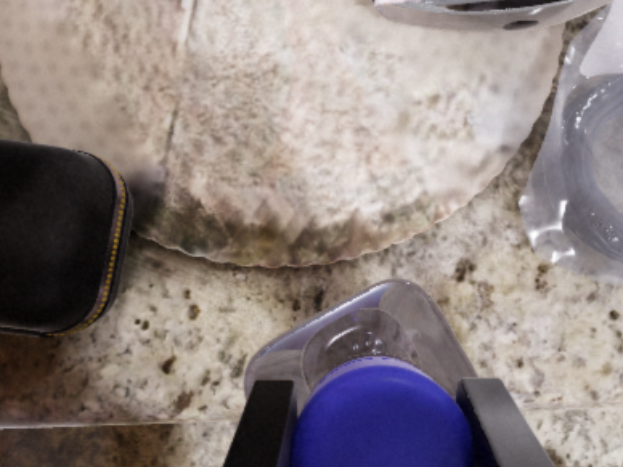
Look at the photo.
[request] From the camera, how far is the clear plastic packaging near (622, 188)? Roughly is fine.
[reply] The depth is 9 inches.
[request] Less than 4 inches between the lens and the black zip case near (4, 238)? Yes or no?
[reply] No.
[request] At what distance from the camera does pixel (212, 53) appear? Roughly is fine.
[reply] Looks like 11 inches.
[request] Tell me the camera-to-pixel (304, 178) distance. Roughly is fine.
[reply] I'd say 10 inches.
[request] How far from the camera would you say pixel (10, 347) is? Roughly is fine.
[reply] It's 10 inches away.
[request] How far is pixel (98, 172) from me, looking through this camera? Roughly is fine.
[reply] 9 inches or so.
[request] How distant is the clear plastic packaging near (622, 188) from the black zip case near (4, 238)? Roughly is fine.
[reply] 13 inches
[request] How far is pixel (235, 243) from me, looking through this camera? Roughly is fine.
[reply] Estimated at 10 inches.
